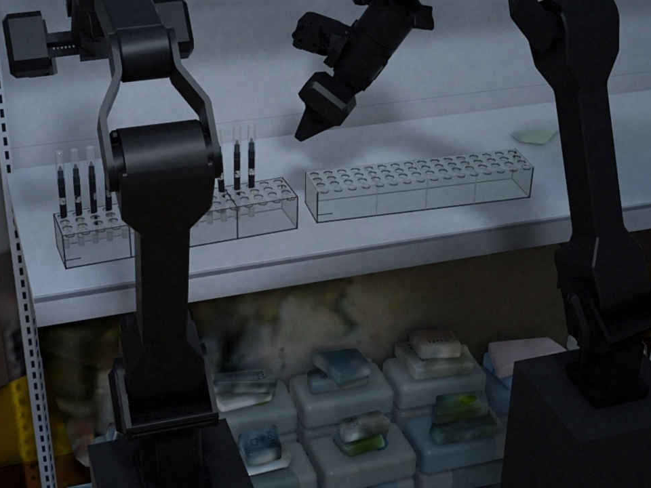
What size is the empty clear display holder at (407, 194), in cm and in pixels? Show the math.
Actual size ≈ 31.0 cm
Edges: (305, 198), (532, 172)
Size in the image = √((532 - 305)² + (198 - 172)²) = 228 px
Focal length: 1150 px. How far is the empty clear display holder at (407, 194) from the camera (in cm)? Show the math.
Distance = focal length × actual size / size in the image = 1150 × 31.0 / 228 = 156.4 cm
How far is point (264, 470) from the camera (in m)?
1.813
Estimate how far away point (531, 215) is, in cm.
152.4
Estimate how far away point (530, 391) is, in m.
1.212
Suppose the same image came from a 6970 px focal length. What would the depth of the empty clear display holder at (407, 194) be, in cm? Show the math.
Distance = focal length × actual size / size in the image = 6970 × 31.0 / 228 = 947.7 cm
